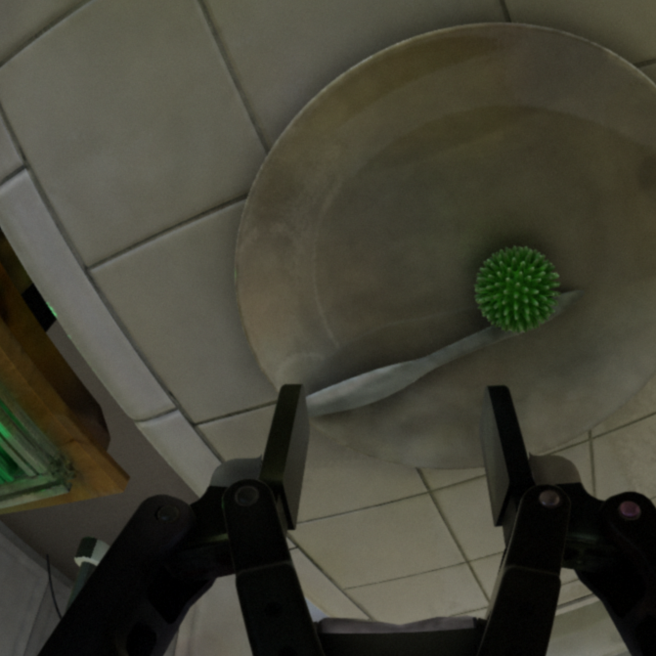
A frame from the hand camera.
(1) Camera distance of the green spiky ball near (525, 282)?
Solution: 18.7 centimeters
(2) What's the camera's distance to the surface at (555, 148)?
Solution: 18.1 centimeters
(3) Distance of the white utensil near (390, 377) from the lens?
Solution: 22.7 centimeters
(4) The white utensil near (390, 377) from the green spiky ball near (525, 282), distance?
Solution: 7.6 centimeters
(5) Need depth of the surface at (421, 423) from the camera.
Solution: 25.5 centimeters
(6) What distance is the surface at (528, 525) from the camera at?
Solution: 9.3 centimeters
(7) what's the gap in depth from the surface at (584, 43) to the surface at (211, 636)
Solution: 135.9 centimeters
